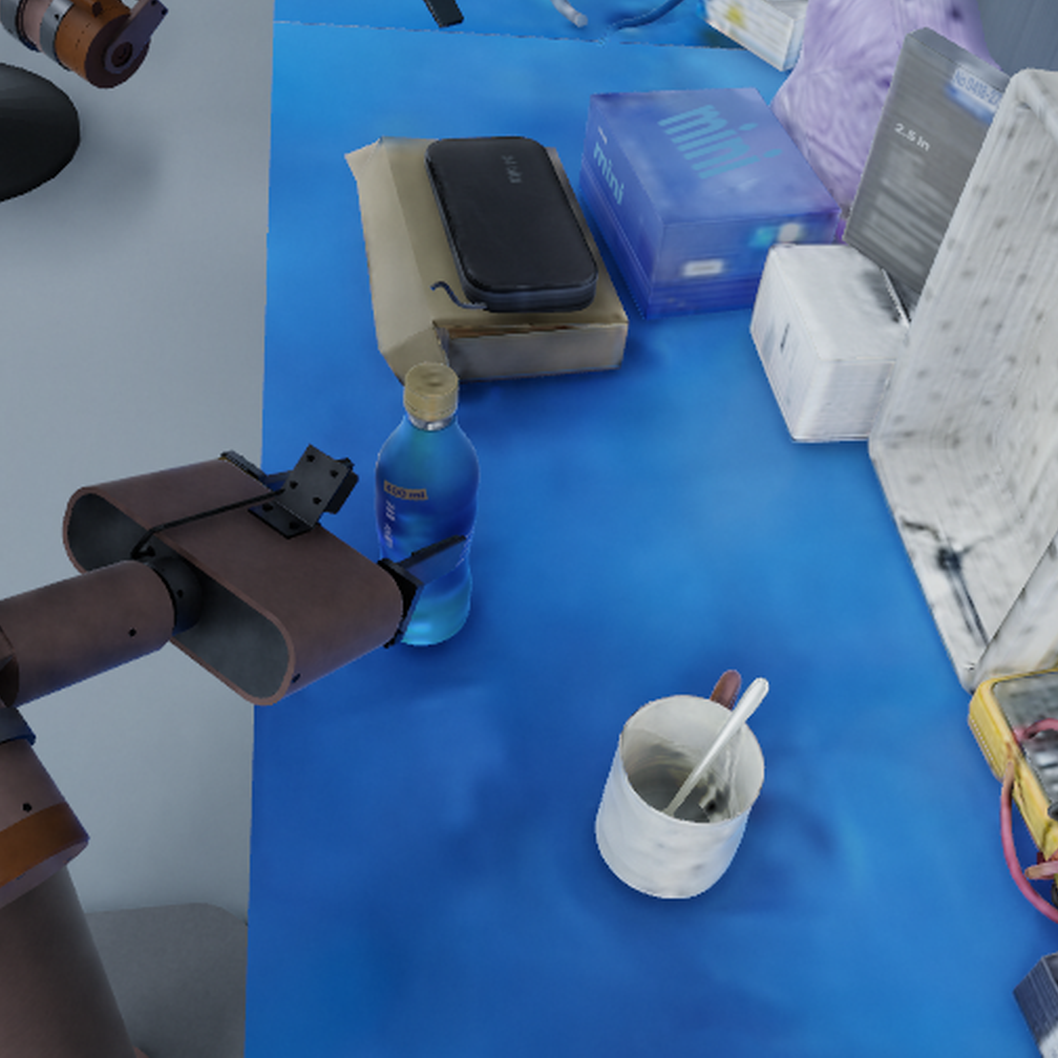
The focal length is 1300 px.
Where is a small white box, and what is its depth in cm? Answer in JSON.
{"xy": [832, 370], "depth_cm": 98.2}
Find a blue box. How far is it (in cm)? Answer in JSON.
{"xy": [712, 223], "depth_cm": 105.5}
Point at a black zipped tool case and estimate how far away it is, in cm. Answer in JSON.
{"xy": [506, 225], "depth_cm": 103.7}
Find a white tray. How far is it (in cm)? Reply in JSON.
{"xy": [996, 422], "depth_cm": 101.2}
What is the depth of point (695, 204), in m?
1.07
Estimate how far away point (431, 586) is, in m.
0.80
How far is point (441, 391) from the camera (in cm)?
70.3
